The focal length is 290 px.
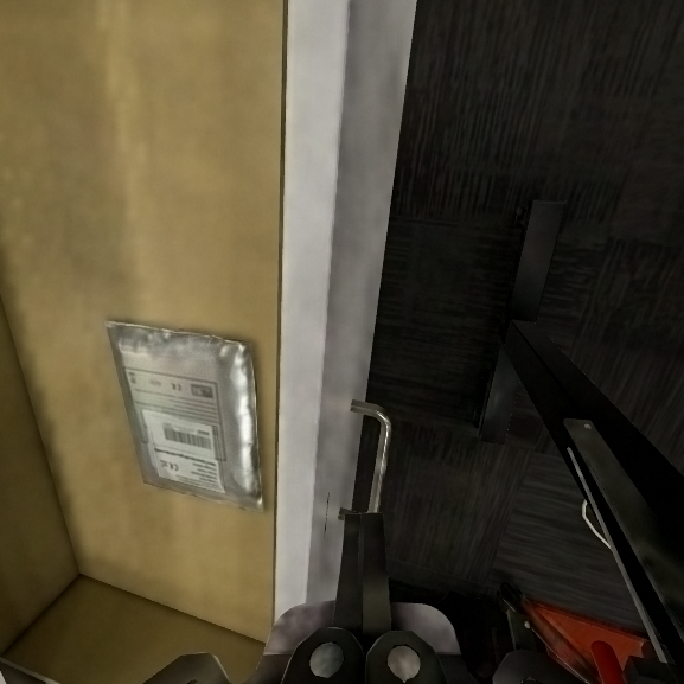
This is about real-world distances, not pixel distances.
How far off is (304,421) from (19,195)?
323mm

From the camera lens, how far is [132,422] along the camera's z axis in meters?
0.319

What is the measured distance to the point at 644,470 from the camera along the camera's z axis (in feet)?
0.909

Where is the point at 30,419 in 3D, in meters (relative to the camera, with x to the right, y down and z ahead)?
(-0.335, 0.074, 0.374)

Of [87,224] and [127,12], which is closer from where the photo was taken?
[127,12]

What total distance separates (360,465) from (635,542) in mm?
972

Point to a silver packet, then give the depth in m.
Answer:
(193, 434), 0.294 m

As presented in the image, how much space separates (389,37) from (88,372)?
376mm

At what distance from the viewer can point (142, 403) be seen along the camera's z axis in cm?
29.9

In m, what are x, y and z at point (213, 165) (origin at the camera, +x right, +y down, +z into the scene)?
(-0.087, -0.127, 0.197)

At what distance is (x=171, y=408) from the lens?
290mm

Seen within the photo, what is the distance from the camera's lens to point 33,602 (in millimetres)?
447

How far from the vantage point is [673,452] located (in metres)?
0.737

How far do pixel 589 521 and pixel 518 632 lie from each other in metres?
0.900

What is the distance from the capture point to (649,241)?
1.808 feet

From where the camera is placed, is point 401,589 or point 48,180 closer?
point 48,180

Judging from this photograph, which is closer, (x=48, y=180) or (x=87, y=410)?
(x=48, y=180)

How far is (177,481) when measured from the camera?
1.091 ft
